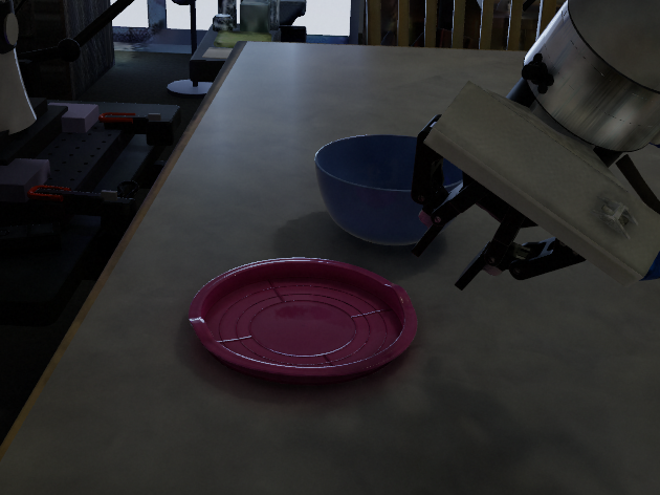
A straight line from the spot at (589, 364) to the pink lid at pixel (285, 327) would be 0.23 m long.
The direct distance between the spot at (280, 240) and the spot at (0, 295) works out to 0.26 m.
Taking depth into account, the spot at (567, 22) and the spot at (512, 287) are 0.32 m apart.
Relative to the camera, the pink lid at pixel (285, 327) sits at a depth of 0.67 m.
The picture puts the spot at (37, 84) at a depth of 1.23 m.
